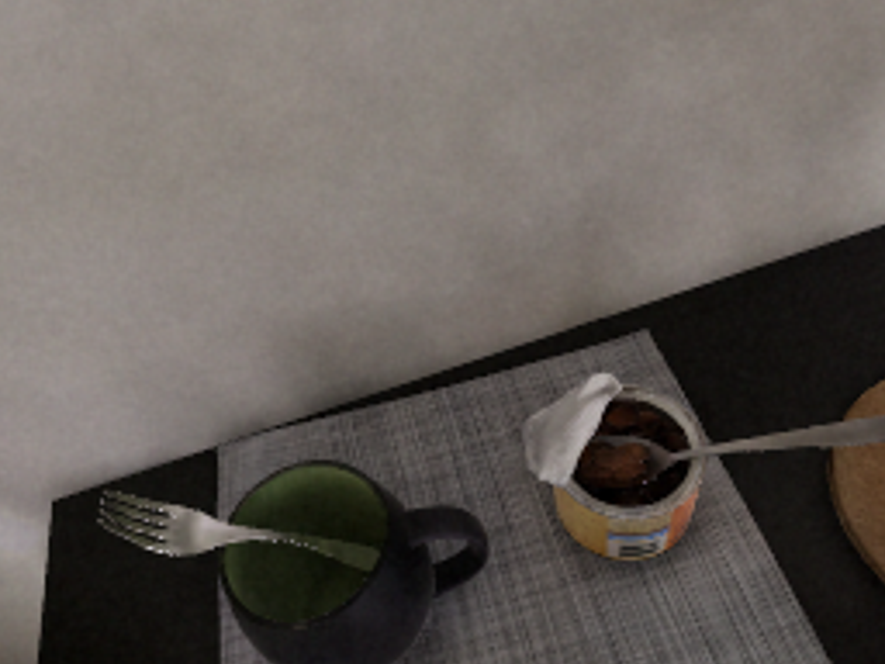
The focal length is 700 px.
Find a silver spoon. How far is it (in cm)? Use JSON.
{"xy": [848, 434], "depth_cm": 33.2}
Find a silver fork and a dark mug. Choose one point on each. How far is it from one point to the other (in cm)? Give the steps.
Silver fork: at (195, 537), depth ≈ 33.9 cm
Dark mug: at (385, 613), depth ≈ 33.5 cm
Offset in the image plane ≈ 9.9 cm
Depth offset = 33.9 - 33.5 = 0.4 cm
Distance = √(offset in the image plane² + depth offset²) = √(9.9² + 0.4²) = 9.9 cm
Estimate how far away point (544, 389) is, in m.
0.50
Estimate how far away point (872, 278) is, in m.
0.51
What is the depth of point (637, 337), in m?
0.51
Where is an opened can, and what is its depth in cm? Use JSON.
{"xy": [617, 530], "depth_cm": 38.3}
